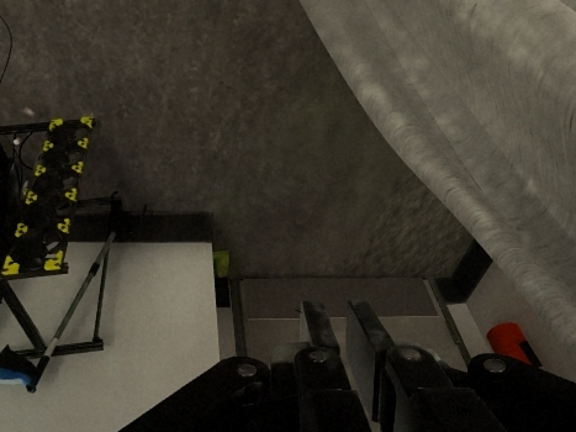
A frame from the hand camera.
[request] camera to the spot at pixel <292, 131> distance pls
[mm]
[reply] approx. 1739 millimetres
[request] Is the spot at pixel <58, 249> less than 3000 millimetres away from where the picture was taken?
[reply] yes
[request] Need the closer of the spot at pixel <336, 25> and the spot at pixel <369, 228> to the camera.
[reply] the spot at pixel <336, 25>
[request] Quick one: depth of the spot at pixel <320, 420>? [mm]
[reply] approx. 95 millimetres
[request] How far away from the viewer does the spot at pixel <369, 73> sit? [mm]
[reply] approx. 705 millimetres
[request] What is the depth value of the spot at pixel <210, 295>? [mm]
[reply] approx. 1655 millimetres
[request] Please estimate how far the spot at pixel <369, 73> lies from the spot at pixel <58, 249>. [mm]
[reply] approx. 880 millimetres
